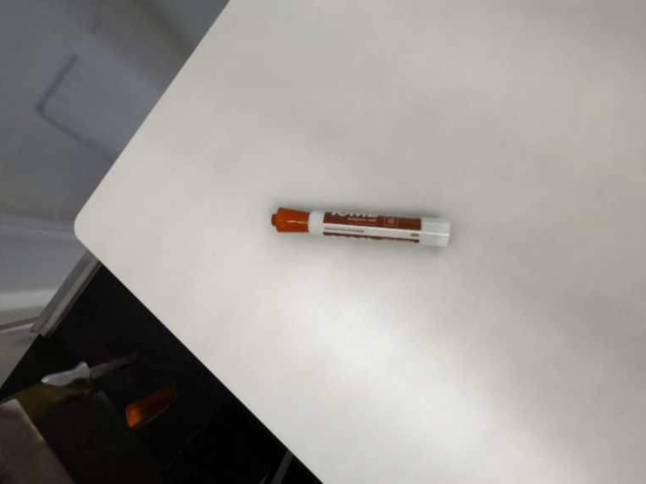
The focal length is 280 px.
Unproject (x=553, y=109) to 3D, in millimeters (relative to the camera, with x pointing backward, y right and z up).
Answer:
(-185, 152, 89)

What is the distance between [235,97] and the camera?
231mm

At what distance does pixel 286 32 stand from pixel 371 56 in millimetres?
75

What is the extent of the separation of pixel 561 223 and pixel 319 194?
0.529ft

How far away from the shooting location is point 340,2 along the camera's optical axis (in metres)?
0.22

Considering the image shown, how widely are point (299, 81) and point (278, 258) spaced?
0.467 feet

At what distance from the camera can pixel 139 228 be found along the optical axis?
0.776ft

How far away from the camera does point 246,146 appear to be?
22.5 cm

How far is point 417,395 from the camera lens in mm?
185

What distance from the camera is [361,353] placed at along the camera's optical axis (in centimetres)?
19.4

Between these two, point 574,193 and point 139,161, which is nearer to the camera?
point 574,193

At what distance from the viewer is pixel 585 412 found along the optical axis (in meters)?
0.17

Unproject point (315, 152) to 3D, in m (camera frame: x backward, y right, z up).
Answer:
(-0.213, -0.007, 0.069)

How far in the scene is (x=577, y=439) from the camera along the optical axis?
16.6 cm

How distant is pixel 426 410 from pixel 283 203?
0.17 metres

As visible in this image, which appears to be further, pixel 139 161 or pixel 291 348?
pixel 139 161

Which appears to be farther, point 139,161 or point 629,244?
point 139,161
